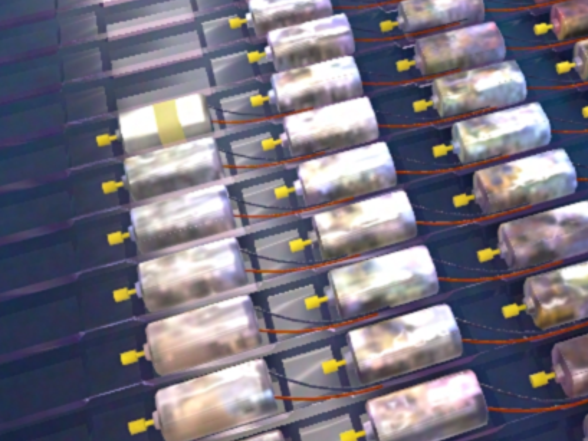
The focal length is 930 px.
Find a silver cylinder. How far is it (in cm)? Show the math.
Position in the image: (140, 131)
Edges: (197, 94), (207, 133)
Size in the image = √((207 - 197)² + (133 - 94)²) = 40 px
Real size ≈ 1.1 cm
Depth = focal length × real size / size in the image = 930 × 1.1 / 40 = 25.6 cm
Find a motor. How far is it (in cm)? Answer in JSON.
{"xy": [531, 174], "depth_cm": 22.1}
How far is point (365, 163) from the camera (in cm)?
22.6
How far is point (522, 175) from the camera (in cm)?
22.1
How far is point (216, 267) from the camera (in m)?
0.209
